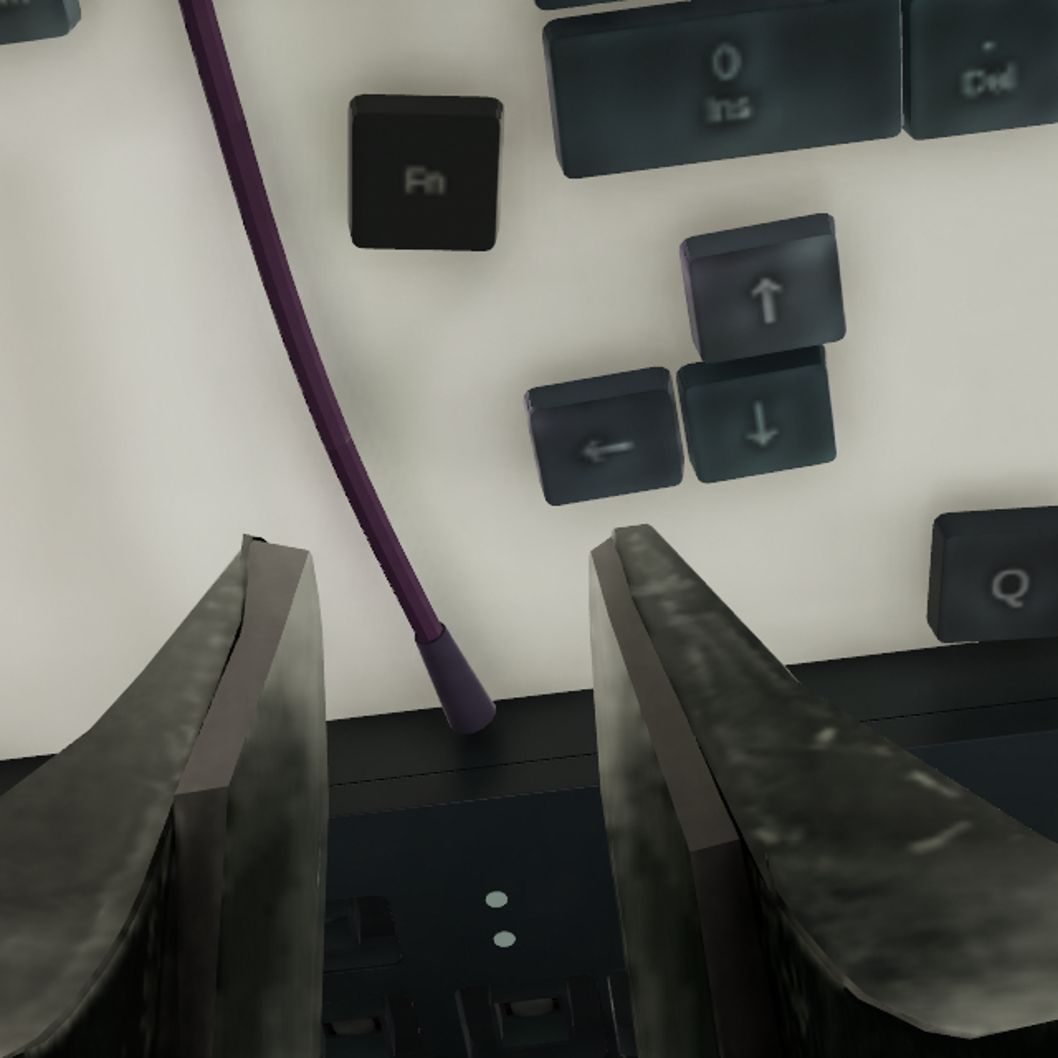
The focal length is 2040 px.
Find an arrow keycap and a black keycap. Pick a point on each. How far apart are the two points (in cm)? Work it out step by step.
Arrow keycap: pixel (637, 450), depth: about 22.3 cm
Black keycap: pixel (448, 142), depth: about 20.3 cm
Gap across the image: about 3.6 cm
Depth gap = 22.3 - 20.3 = 2.0 cm
Straight-line distance = sqrt(gap across the image^2 + depth gap^2) = sqrt(3.6^2 + 2.0^2) = 4.1 cm
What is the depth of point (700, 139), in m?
0.20
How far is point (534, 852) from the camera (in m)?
0.24
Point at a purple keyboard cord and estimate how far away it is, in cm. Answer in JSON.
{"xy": [283, 298], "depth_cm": 21.4}
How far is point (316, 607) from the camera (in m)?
0.15
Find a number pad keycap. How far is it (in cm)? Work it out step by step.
Location: (680, 57)
Edge pixels: (549, 100), (902, 54)
Size in the image = sqrt((902 - 549)^2 + (100 - 54)^2) = 356 px
True size: about 3.4 cm
Distance from the camera = focal length * true size / size in the image = 2040 * 3.4 / 356 = 19.5 cm
